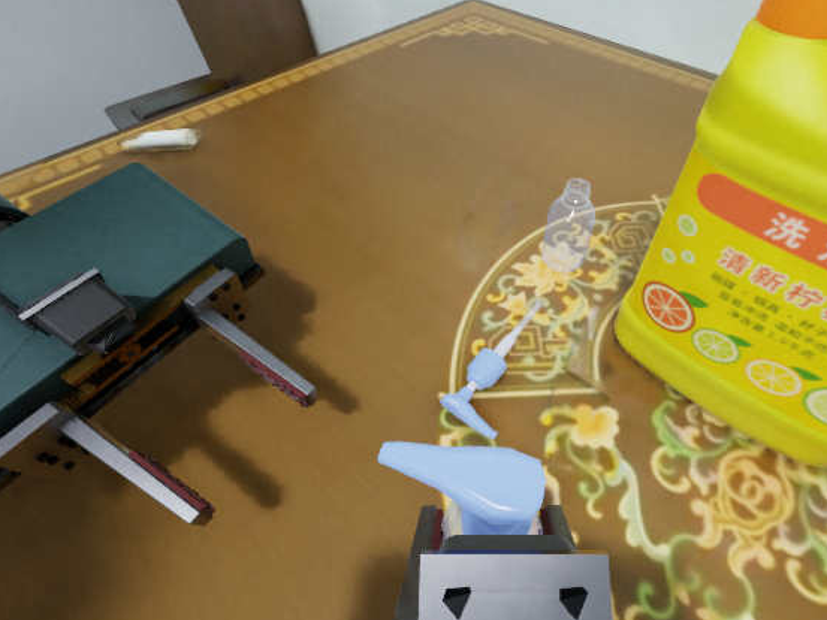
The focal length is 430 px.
<question>Is the target, the clear small bottle at <567, 257>, left or right of where the fingers are?</question>
<answer>right</answer>
<question>am i left of the yellow jug at <812, 229>
True or false?</question>
<answer>True.</answer>
<question>Compute the distance along the gripper's forward axis from the finger tips to the yellow jug at <812, 229>. (in inches) Number only.</question>
<answer>1.2</answer>
<question>Looking at this wrist-camera photo, should the end effector go up or down to be pointed right at the yellow jug at <812, 229>?</question>
<answer>up</answer>
